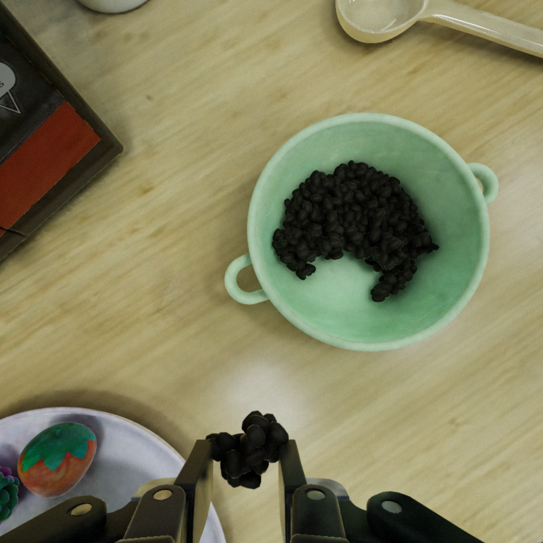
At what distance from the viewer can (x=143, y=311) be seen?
0.237m

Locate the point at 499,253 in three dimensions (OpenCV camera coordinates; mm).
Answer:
(185, -13, 252)

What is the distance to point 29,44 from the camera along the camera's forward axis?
14.3 centimetres

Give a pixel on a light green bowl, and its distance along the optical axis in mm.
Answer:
(442, 182), 220 mm

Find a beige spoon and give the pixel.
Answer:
(372, 16)

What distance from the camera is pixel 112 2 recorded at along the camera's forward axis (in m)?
0.257

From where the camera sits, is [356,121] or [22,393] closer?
[356,121]

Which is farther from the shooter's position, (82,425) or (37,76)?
(82,425)

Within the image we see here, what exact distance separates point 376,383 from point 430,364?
45 millimetres

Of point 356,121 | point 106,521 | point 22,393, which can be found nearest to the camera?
point 106,521

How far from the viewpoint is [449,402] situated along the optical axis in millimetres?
236

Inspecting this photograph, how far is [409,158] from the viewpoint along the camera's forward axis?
22.7 cm

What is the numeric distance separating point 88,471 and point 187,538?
0.196m

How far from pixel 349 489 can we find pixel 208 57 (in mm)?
374

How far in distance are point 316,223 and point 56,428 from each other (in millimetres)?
241

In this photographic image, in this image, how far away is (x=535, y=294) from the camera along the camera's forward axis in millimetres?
248

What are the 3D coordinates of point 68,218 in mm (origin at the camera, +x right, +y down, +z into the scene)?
(-170, -44, 244)

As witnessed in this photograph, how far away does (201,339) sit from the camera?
235 mm

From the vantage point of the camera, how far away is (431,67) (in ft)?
0.887

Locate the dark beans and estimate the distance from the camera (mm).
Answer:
[355,226], 237 mm
